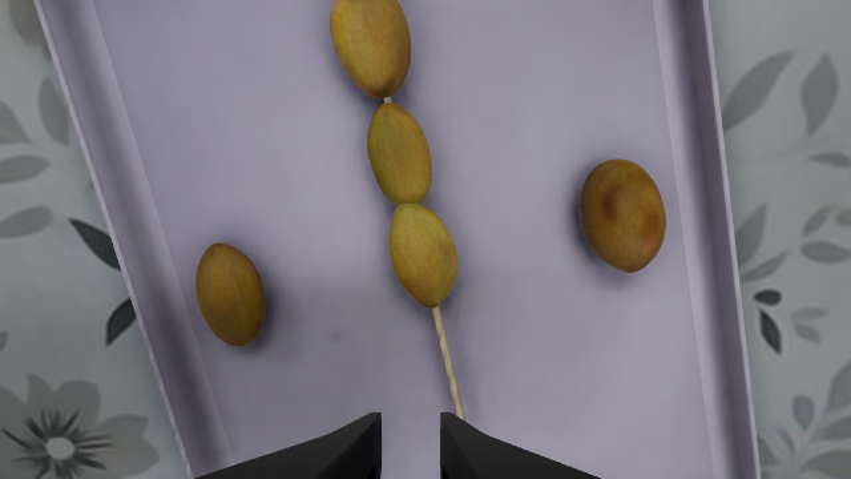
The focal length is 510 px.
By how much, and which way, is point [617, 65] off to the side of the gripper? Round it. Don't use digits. Right: seven centimetres
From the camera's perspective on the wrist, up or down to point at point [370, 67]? Up
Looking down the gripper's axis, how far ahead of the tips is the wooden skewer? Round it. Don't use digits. Six centimetres
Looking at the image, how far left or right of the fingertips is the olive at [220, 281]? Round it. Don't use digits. Left: seven centimetres
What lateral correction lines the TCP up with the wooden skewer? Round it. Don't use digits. Right: one centimetre
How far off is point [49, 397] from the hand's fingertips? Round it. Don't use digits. Seventeen centimetres
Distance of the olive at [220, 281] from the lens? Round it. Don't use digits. Eighteen centimetres
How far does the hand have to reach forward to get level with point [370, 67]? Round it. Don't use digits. Five centimetres
